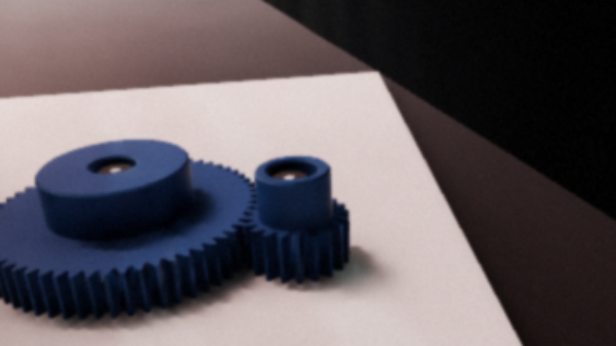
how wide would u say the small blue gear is 0.9in
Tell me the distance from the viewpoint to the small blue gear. 5.6in
